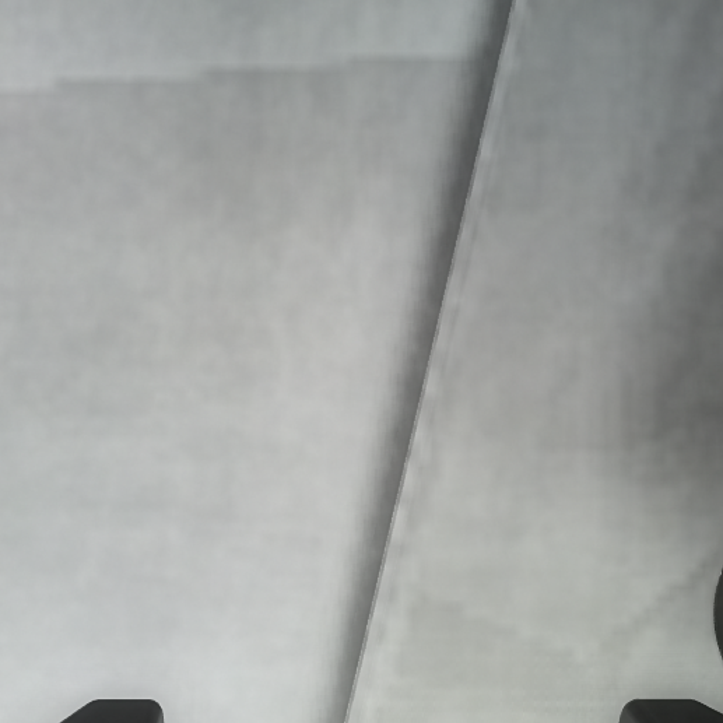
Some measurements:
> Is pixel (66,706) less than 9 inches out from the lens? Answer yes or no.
Yes
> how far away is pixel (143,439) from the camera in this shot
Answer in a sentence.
The camera sees pixel (143,439) at a depth of 5.0 inches.
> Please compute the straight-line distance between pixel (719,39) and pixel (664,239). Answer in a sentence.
The 3D distance between pixel (719,39) and pixel (664,239) comes to 0.6 inches.
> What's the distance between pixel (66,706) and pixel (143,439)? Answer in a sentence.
The straight-line distance between pixel (66,706) and pixel (143,439) is 0.9 inches.
